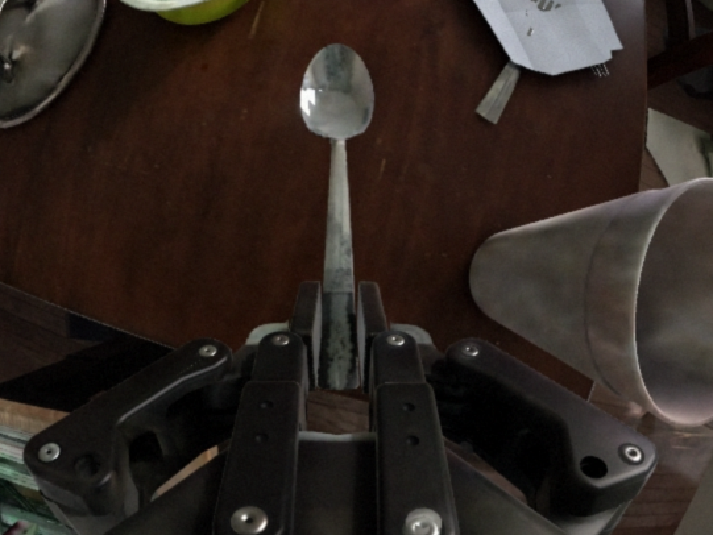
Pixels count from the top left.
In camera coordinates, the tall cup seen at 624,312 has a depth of 11 cm.
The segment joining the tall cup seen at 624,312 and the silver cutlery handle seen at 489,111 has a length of 23 cm.
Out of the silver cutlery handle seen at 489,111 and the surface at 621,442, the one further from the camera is the silver cutlery handle seen at 489,111.
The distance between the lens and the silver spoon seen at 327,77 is 19 cm.
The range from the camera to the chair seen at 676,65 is 36 cm.
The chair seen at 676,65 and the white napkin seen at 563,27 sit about 21 cm from each other.
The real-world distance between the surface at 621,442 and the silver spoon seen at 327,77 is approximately 19 cm.
